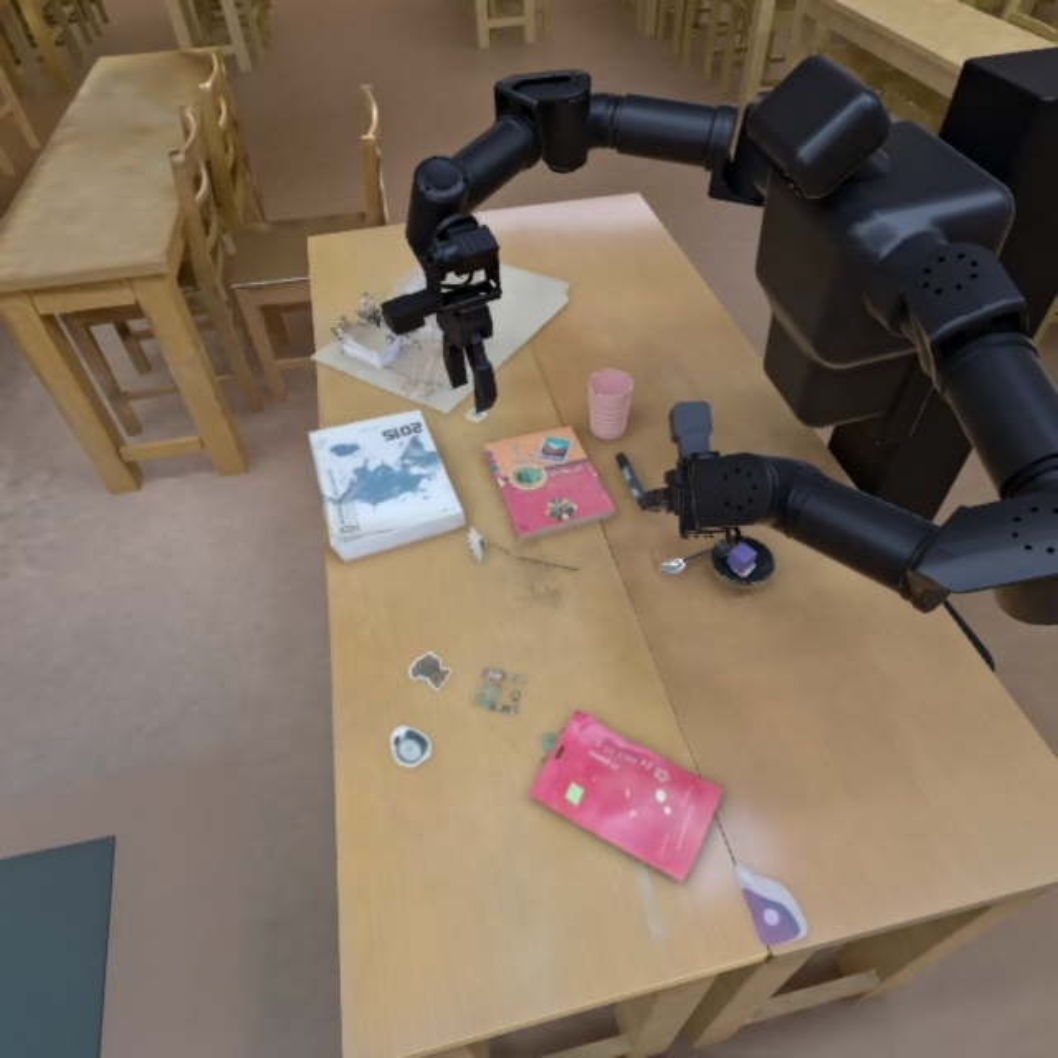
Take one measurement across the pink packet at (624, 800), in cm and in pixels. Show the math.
Physical size ~ 12.1 cm
Edges: (605, 837), (652, 752)
Apparent size = sqrt((652 - 605)**2 + (837 - 752)**2) = 97 px
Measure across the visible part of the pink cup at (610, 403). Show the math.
Physical size ~ 12.4 cm
Edges: (610, 369), (610, 439)
Apparent size = 439 - 369 = 70 px
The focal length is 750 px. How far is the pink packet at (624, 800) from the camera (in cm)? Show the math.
Distance = focal length * physical size / apparent size = 750 * 12.1 / 97 = 93.6 cm
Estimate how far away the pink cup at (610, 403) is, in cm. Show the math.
Distance = focal length * physical size / apparent size = 750 * 12.4 / 70 = 132.9 cm
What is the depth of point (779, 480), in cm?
76.4
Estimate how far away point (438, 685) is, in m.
1.036
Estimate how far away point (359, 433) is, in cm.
134.5
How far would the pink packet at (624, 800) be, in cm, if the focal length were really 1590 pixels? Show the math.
Distance = focal length * physical size / apparent size = 1590 * 12.1 / 97 = 198.3 cm
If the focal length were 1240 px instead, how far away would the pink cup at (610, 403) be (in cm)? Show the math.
Distance = focal length * physical size / apparent size = 1240 * 12.4 / 70 = 219.7 cm
